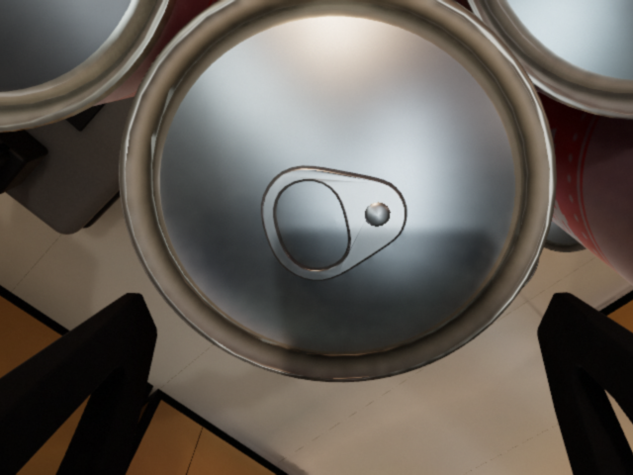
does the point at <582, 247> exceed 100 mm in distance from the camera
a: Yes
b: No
a
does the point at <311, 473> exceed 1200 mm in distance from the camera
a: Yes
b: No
a
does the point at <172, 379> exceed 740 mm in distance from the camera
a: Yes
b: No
a
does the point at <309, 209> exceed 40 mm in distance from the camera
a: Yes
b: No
a
